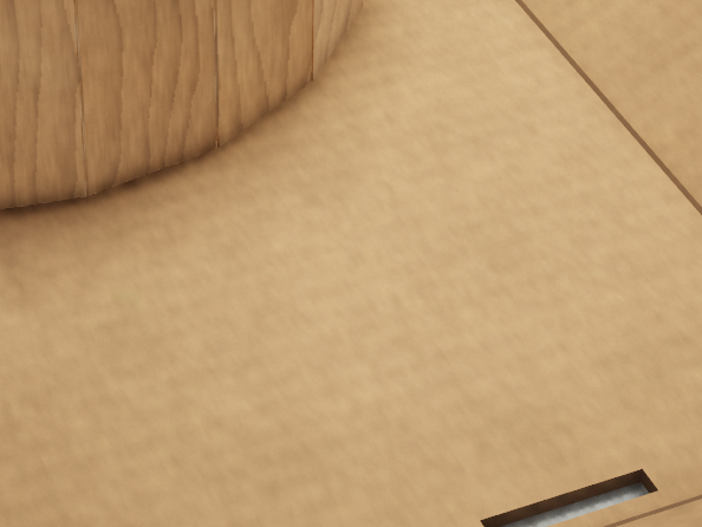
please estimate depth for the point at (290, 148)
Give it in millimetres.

413

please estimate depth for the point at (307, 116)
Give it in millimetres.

419

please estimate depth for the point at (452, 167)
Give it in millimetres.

410

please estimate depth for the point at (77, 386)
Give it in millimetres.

369

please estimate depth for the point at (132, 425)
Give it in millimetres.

363

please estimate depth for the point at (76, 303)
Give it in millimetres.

383

